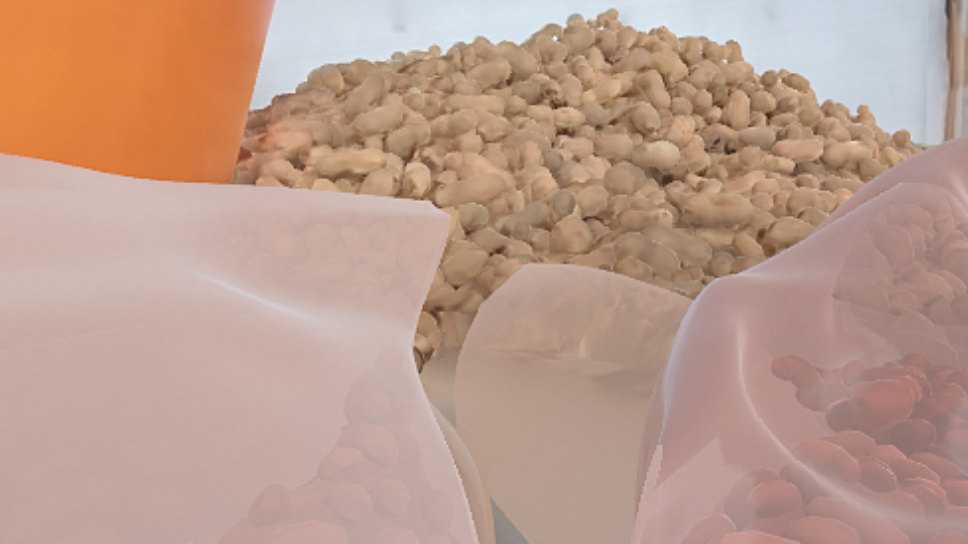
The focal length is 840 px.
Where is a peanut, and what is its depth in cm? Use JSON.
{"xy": [709, 213], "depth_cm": 40.1}
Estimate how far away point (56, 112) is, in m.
0.28
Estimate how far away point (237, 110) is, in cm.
40.2
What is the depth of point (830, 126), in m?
0.61
